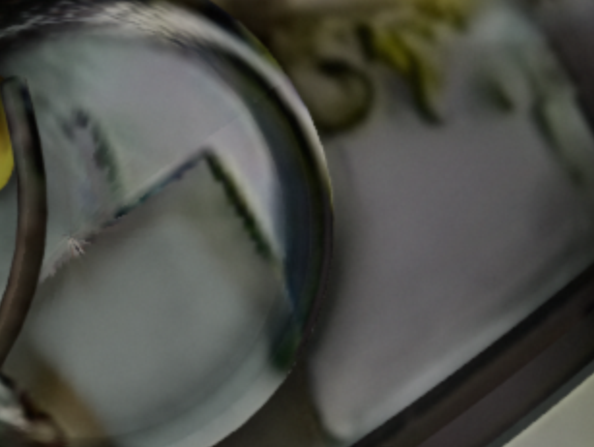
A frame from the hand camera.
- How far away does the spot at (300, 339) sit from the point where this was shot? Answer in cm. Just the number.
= 16.4
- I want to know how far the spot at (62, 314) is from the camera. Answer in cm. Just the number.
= 16.8
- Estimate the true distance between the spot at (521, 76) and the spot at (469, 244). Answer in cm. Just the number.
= 6.1
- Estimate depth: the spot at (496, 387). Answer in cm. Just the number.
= 16.8
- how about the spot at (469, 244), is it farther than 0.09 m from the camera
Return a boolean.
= true
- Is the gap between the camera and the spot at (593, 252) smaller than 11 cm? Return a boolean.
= false
